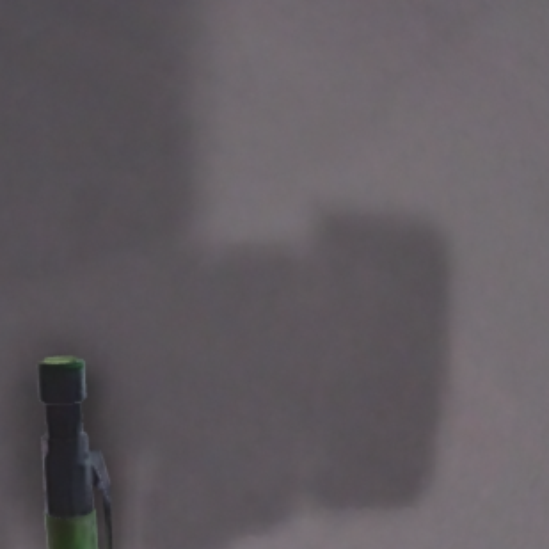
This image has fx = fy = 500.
Could you estimate how far the green pencil located at 61,489 is from the camera?
A: 2.2cm
B: 9.1cm
C: 4.5cm
D: 18.3cm
B
Could you estimate how far the spot at 63,404 is from the camera?
A: 28.0cm
B: 48.6cm
C: 16.2cm
D: 9.3cm
D
Could you estimate how far the spot at 68,519 is from the camera?
A: 9.0cm
B: 4.5cm
C: 6.4cm
D: 3.2cm
A
